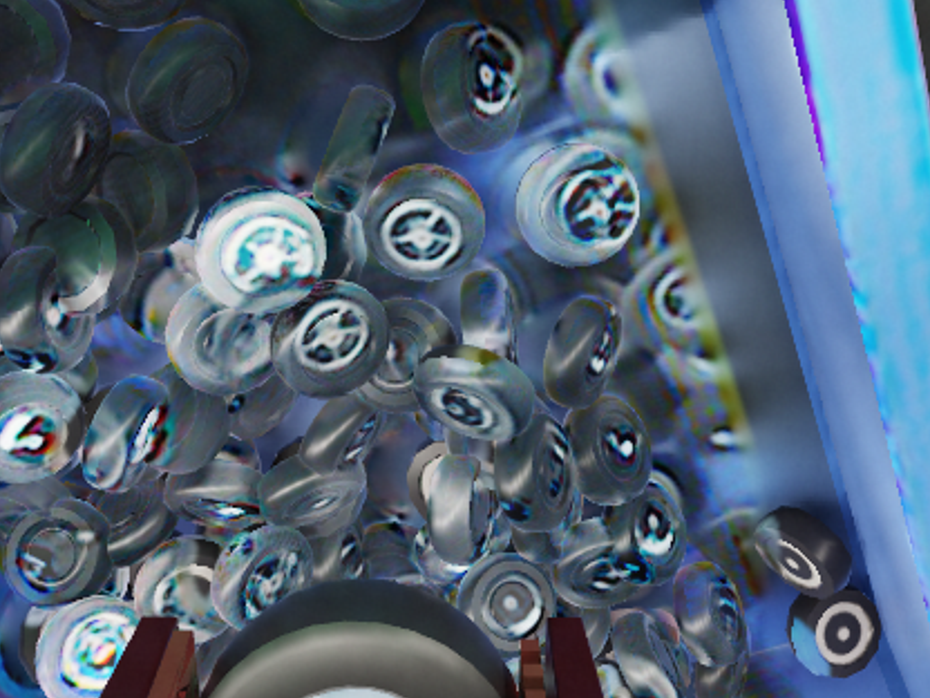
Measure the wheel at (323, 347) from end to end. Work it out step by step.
True span ≈ 3.4 cm
Edge pixels: (283, 380), (379, 302)
Span in pixels = √((379 - 283)² + (380 - 302)²) = 124 px
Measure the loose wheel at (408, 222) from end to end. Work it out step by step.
True span ≈ 3.4 cm
Edge pixels: (364, 222), (484, 222)
Span in pixels = 484 - 364 = 120 px
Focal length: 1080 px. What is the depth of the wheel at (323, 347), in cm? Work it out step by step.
Distance from the camera = focal length · true span / span in pixels = 1080 · 3.4 / 124 = 29.6 cm
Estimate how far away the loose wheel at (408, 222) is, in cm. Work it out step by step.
Distance from the camera = focal length · true span / span in pixels = 1080 · 3.4 / 120 = 30.6 cm
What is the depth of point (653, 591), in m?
0.404
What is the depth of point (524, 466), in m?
0.301
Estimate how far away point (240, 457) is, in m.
0.347
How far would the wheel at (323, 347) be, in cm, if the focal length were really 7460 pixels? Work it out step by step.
Distance from the camera = focal length · true span / span in pixels = 7460 · 3.4 / 124 = 204.5 cm
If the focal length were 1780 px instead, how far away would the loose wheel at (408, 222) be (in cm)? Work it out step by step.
Distance from the camera = focal length · true span / span in pixels = 1780 · 3.4 / 120 = 50.4 cm
